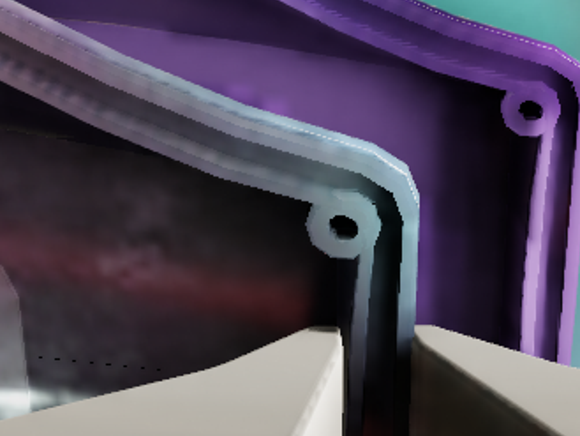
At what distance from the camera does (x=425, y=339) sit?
0.095m

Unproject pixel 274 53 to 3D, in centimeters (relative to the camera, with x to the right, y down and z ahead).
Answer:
(-0.2, -1.7, 13.4)

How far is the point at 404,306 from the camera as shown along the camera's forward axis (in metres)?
0.098

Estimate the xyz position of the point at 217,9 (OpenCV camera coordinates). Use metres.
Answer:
(-0.007, -0.021, 0.130)

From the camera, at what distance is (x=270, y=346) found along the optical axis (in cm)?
9.0

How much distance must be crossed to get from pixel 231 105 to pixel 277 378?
1.14 inches

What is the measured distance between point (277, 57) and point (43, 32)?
0.045 meters

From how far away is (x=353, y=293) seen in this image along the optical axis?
99 mm

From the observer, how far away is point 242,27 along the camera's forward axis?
0.132 m

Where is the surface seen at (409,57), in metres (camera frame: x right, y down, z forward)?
(0.011, -0.015, 0.121)

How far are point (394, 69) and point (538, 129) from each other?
0.056 feet

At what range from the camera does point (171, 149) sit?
9.5cm

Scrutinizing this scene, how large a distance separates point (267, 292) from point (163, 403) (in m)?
0.049

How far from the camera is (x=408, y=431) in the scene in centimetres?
10.3

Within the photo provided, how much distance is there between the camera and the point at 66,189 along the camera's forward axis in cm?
10.9

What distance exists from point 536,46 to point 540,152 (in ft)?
0.035

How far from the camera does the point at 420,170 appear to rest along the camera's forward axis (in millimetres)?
137
